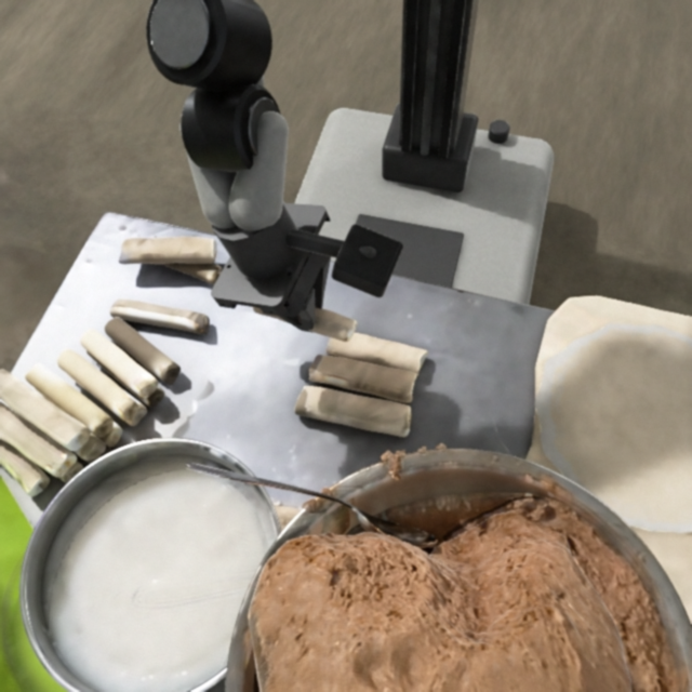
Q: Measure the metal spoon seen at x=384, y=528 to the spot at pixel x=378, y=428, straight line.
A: 0.128 meters
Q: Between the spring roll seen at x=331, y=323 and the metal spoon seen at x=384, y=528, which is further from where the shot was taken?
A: the spring roll
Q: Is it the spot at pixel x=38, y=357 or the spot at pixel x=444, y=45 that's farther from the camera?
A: the spot at pixel x=444, y=45
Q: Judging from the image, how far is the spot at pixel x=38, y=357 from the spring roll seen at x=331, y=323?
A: 0.309 meters
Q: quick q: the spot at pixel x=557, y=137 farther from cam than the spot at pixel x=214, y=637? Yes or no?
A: yes
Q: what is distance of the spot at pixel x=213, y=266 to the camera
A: 0.715 meters
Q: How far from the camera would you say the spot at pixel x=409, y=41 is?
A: 1.048 meters
